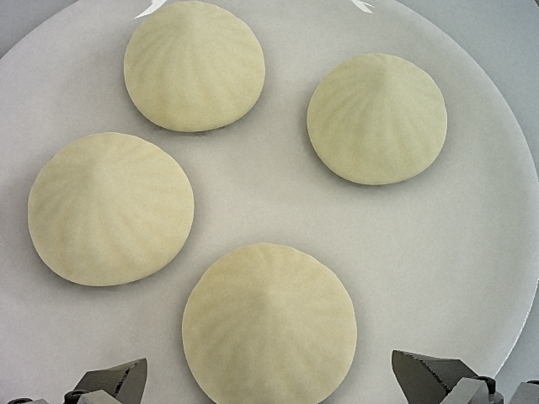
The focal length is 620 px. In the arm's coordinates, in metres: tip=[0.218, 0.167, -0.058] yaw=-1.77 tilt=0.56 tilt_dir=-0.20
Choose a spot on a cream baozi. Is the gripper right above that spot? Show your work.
Cream baozi: at (243, 327)
Spot straight below the gripper: (266, 377)
Gap right in the picture ≈ -0.009 m
Gap up in the picture ≈ 0.020 m
Picture right, in the arm's axes = (cos(yaw), sin(yaw)) = (cos(-1.77), sin(-1.77)) = (-0.198, -0.980)
Picture up, in the arm's axes = (-sin(yaw), cos(yaw)) = (0.980, -0.198)
Move = gap right · picture right + gap up · picture up = -0.009 · (-0.198, -0.980) + 0.020 · (0.980, -0.198) = (0.021, 0.005) m
New position = tip + move = (0.218, 0.167) + (0.021, 0.005) = (0.239, 0.172) m
Length of the move = √(0.021² + 0.005²) = 0.022 m
Lined up (within 0.02 m)? 0.022 ≥ 0.02, so no
